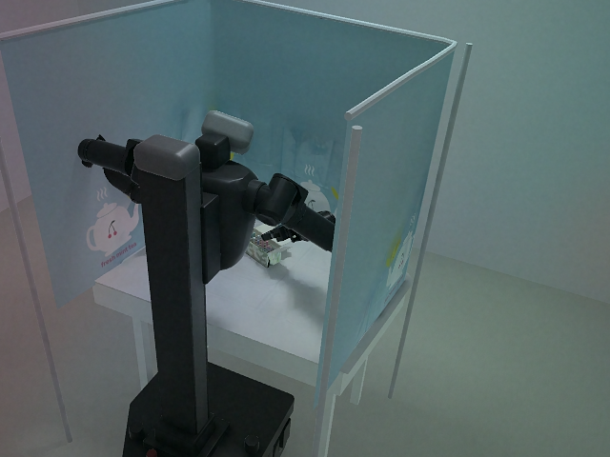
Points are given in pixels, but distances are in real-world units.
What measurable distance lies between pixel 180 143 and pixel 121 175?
2.260ft

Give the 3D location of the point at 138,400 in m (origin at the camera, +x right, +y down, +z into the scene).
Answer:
(-0.666, 0.689, 2.286)

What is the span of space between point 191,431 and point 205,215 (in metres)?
0.890

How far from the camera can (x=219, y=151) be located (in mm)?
1686

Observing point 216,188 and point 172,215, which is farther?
point 216,188

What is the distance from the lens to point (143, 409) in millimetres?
2249

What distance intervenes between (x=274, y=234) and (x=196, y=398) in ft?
2.169

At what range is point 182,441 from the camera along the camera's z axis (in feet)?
6.669

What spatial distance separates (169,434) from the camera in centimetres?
204.7

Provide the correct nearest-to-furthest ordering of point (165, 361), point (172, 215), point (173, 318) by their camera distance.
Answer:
point (172, 215) → point (173, 318) → point (165, 361)

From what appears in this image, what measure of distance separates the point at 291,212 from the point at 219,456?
101.3 cm

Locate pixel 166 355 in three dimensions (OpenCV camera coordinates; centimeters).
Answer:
(-45.7, 41.9, 187.9)

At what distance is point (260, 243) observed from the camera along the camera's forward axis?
238.8 cm

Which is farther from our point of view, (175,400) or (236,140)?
(175,400)

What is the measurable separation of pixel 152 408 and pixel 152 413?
0.024 metres

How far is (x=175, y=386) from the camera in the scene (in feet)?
6.375

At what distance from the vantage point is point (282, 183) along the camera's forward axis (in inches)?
65.95

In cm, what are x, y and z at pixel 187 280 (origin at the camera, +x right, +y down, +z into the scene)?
(-34.2, 15.1, 165.8)

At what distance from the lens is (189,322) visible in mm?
1747

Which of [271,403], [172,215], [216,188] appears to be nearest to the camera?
[172,215]

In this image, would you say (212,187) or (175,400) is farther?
(175,400)

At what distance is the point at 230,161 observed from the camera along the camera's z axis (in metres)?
1.760

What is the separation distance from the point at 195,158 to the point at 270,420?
3.994 feet
